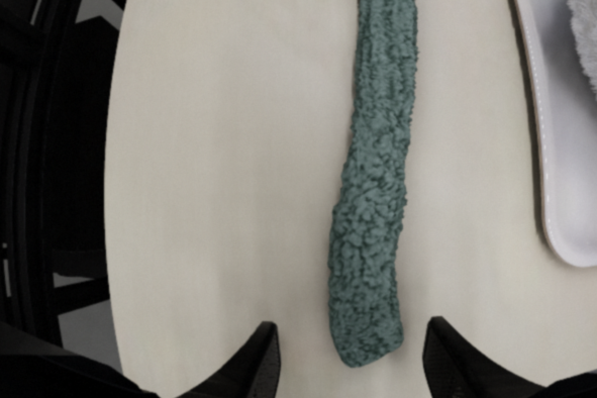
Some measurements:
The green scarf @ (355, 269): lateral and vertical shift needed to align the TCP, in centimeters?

0.2 right, 1.6 up

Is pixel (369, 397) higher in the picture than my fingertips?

no

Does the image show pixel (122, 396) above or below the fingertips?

below

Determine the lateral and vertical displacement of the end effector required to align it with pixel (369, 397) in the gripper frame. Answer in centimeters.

1.2 right, 7.1 down

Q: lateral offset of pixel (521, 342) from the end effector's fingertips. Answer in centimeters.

10.3 right

